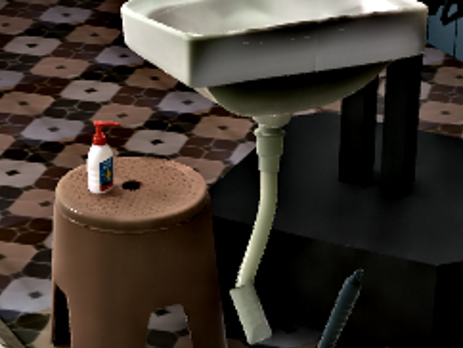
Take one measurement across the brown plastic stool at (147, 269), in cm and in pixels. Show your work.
Physical size ≈ 32.2 cm
Endpoints: (51, 281), (216, 262)
Size in pixels = √((216 − 51)² + (281 − 262)²) = 166 px
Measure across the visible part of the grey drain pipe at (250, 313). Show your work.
Physical size ≈ 9.3 cm
Endpoints: (240, 286), (261, 339)
Size in pixels = √((261 − 240)² + (339 − 286)²) = 57 px
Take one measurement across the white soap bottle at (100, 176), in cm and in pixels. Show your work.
Physical size ≈ 8.9 cm
Endpoints: (100, 147), (100, 193)
Size in pixels = 193 − 147 = 46 px
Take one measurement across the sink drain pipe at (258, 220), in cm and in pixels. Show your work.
Physical size ≈ 25.9 cm
Endpoints: (251, 282), (270, 126)
Size in pixels = √((270 − 251)² + (282 − 126)²) = 157 px
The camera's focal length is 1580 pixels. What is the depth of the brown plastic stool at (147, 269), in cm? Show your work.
Depth = focal length × physical size / size in pixels = 1580 × 32.2 / 166 = 306.5 cm
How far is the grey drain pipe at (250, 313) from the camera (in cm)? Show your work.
Depth = focal length × physical size / size in pixels = 1580 × 9.3 / 57 = 257.8 cm
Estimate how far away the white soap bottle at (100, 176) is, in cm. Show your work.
Depth = focal length × physical size / size in pixels = 1580 × 8.9 / 46 = 305.7 cm
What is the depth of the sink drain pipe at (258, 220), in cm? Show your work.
Depth = focal length × physical size / size in pixels = 1580 × 25.9 / 157 = 260.6 cm
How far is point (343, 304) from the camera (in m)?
2.714
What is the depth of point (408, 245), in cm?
313.2
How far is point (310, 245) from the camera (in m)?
3.145
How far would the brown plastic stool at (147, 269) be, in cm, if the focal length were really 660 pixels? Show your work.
Depth = focal length × physical size / size in pixels = 660 × 32.2 / 166 = 128.0 cm
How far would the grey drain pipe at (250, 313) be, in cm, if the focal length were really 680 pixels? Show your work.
Depth = focal length × physical size / size in pixels = 680 × 9.3 / 57 = 110.9 cm
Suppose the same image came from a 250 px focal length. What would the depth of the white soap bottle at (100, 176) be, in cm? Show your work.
Depth = focal length × physical size / size in pixels = 250 × 8.9 / 46 = 48.4 cm
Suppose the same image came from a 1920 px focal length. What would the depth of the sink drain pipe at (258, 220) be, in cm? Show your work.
Depth = focal length × physical size / size in pixels = 1920 × 25.9 / 157 = 316.7 cm
